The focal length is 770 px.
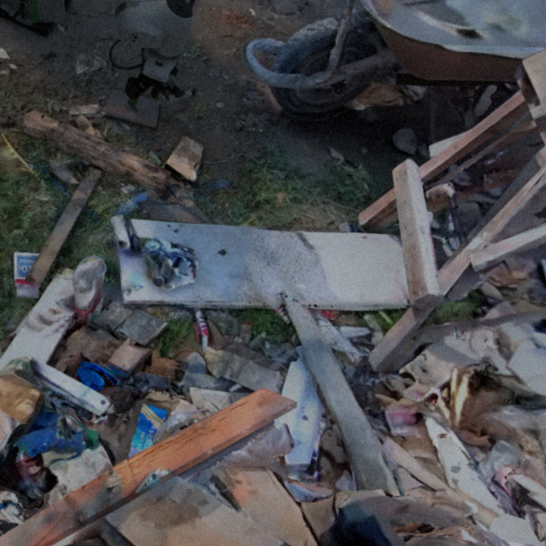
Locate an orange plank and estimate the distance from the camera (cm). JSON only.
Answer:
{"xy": [188, 447], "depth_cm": 124.6}

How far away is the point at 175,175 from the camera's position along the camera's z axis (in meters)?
2.05

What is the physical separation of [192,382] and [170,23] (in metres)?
0.84

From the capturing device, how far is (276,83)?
2.10m

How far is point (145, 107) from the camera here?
2.16 m

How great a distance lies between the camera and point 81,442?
1.37m

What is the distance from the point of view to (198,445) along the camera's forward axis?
124.8 cm

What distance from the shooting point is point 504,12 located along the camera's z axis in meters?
2.36

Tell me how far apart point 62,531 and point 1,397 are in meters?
0.30

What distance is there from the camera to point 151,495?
1.18 metres

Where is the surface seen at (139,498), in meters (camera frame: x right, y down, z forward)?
(-0.203, 0.343, 1.175)

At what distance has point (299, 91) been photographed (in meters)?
2.25

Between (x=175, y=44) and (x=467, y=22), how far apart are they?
909 mm

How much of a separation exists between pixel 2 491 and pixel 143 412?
29.6 centimetres

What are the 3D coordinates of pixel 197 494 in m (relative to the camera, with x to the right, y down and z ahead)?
(-0.115, 0.339, 1.179)

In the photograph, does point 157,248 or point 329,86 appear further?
point 329,86

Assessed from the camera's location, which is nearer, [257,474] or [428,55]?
[257,474]

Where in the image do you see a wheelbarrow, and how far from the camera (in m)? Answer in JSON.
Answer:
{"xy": [441, 1], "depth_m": 2.289}

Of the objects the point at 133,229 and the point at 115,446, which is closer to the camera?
the point at 115,446
